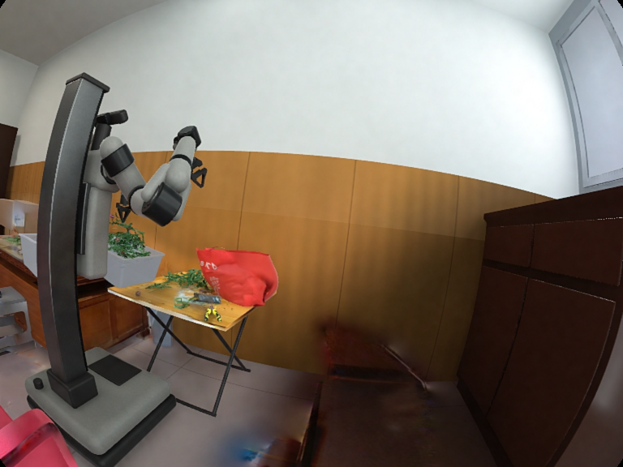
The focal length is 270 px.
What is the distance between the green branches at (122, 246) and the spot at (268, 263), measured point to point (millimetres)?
About 668 millimetres apart.
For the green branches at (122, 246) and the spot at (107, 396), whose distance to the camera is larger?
The green branches at (122, 246) is the more distant one.
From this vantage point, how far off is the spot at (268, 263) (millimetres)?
1182 millimetres, roughly.
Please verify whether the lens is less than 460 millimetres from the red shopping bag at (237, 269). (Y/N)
N
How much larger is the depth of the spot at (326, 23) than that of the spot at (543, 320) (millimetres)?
Depth difference is 772 millimetres.
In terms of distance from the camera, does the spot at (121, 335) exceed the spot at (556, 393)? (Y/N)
Y
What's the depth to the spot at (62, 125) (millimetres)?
The spot at (62, 125) sits about 466 millimetres away.
